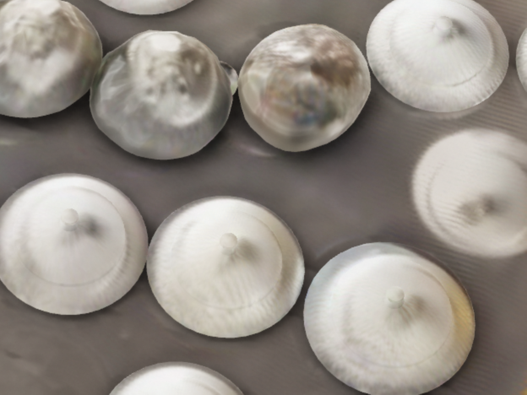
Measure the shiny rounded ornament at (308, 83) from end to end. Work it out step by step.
Real size ~ 2.7 cm
Edge pixels: (244, 117), (362, 55)
Size in the image = sqrt((362 - 244)**2 + (117 - 55)**2) = 133 px
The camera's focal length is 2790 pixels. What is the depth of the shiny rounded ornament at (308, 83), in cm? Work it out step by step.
Depth = focal length * real size / size in the image = 2790 * 2.7 / 133 = 56.6 cm
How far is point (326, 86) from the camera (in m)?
0.549
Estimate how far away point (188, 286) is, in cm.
53.7
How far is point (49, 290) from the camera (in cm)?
53.8
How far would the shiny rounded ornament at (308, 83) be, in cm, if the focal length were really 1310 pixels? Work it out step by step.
Depth = focal length * real size / size in the image = 1310 * 2.7 / 133 = 26.6 cm
